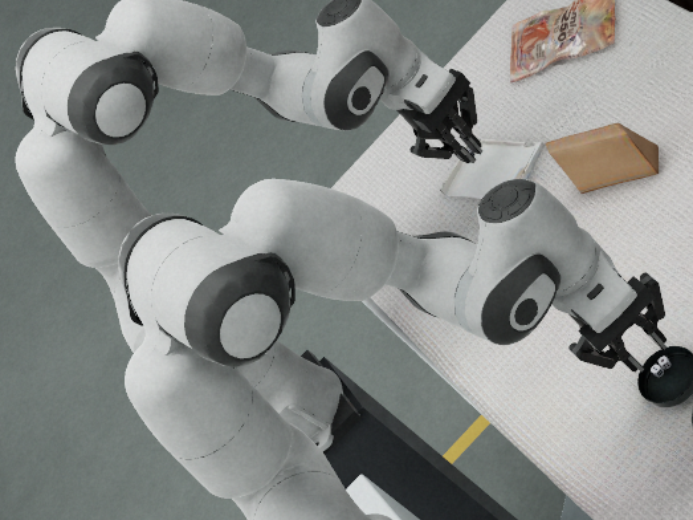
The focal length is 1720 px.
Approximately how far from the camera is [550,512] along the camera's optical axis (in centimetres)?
303.1

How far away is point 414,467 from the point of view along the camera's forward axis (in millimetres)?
2550

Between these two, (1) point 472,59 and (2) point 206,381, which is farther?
(1) point 472,59

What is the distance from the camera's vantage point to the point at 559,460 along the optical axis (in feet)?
7.149

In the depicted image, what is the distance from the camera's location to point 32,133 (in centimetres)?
211.0

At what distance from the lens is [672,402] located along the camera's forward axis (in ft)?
6.900

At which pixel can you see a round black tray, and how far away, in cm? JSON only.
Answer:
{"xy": [680, 369], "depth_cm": 213.8}

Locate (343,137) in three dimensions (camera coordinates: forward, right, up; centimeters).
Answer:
(399.6, -0.6, 28.5)

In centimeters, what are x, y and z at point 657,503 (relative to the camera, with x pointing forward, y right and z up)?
(205.4, 37.2, -29.0)

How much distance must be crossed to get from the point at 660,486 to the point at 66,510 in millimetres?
2075

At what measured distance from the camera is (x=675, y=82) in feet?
7.966

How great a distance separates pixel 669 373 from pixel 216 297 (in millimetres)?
752

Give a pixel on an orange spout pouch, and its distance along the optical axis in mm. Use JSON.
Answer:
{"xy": [577, 31], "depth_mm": 2594}

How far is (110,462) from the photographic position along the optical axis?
3856 millimetres

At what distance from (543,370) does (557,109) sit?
459mm

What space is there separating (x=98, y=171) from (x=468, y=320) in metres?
0.514

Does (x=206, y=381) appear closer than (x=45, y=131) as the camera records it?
Yes

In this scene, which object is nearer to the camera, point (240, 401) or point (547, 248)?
point (240, 401)

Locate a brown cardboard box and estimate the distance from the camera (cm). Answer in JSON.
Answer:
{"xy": [606, 155], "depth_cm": 234.3}

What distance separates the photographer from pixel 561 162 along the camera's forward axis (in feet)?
7.790
